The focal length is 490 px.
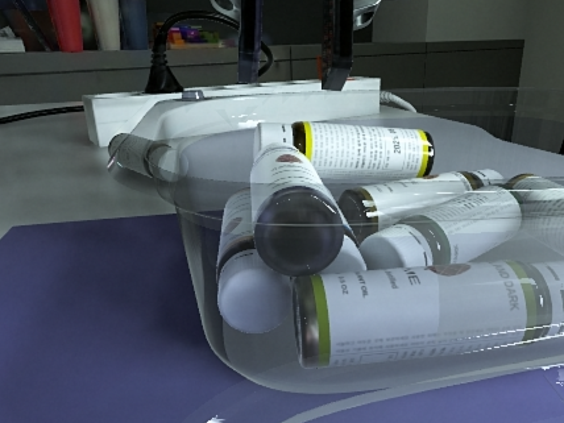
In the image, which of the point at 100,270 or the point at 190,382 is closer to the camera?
the point at 190,382

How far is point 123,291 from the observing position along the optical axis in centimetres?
17.9

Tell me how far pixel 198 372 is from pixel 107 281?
72mm

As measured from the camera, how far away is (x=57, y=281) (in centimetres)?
19.0

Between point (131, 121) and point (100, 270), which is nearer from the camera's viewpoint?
point (100, 270)

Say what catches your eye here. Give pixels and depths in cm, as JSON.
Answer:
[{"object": "cream cup", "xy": [111, 33], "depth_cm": 146.4}, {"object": "red cup", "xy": [67, 21], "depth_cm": 138.4}, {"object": "blue cup", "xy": [131, 13], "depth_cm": 149.0}]

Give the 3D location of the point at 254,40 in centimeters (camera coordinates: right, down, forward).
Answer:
(-0.9, -5.8, 16.9)

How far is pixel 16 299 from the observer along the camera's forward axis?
0.177 meters

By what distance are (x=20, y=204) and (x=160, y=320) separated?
0.581ft

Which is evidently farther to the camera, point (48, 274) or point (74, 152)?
point (74, 152)

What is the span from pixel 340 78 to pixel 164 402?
122 millimetres

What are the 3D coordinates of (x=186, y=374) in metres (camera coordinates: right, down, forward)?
(-0.026, 0.044, 0.132)

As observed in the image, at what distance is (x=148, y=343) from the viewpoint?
147mm

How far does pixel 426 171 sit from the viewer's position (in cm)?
21.6

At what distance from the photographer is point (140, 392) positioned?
0.126 m

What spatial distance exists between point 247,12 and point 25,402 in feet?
0.441

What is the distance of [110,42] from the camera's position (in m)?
1.471

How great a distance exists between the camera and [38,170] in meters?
0.370
